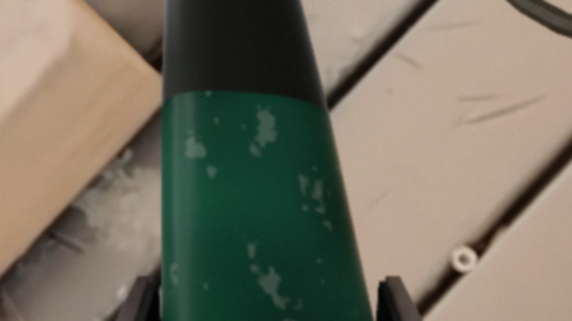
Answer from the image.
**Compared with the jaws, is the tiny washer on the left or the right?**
right

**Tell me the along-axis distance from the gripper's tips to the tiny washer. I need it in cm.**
3.3

